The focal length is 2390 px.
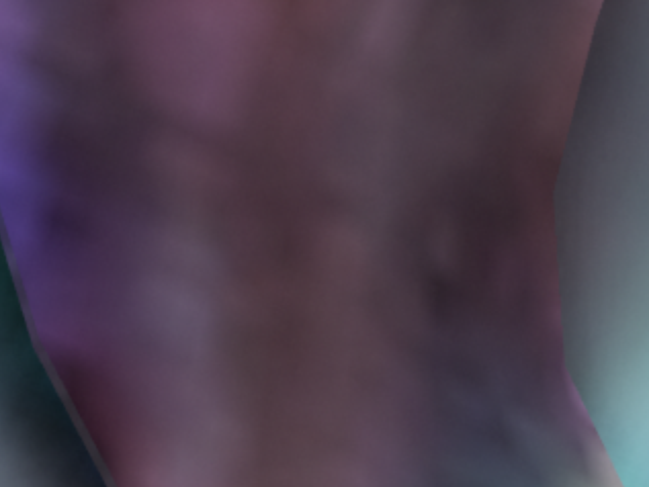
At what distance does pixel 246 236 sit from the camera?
0.395 ft

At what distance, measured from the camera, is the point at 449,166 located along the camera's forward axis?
12.0 cm

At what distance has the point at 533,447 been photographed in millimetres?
121

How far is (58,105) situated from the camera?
0.119 metres

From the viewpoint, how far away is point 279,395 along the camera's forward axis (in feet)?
0.396

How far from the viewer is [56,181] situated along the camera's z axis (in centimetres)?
11.9

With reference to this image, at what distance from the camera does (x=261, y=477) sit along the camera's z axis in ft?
0.395

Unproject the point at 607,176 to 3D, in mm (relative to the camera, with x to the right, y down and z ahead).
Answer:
(15, -4, 130)

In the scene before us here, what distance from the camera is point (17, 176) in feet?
0.390

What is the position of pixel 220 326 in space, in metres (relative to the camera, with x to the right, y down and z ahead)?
(-0.005, 0.004, 0.120)

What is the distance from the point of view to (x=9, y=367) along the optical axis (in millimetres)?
128
